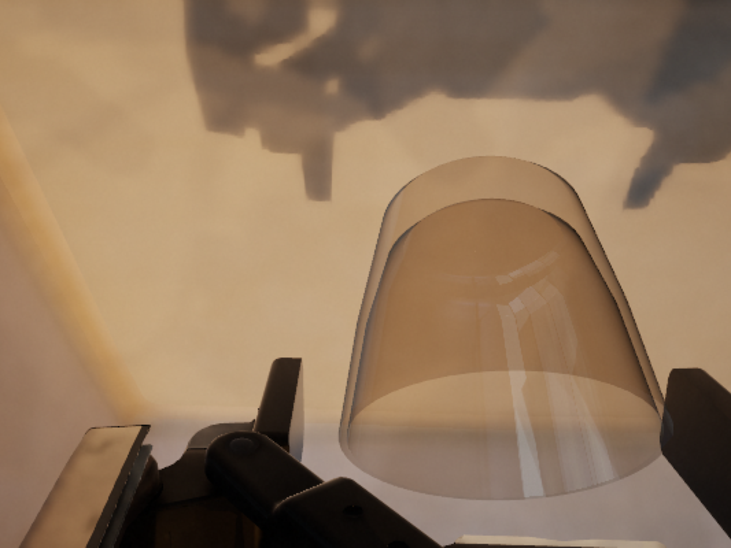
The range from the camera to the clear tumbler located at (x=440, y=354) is 5.5 in.
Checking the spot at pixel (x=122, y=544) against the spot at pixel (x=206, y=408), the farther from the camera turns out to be the spot at pixel (x=206, y=408).
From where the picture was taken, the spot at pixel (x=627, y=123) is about 7.1 in away.
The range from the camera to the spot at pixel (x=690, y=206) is 8.1 in.
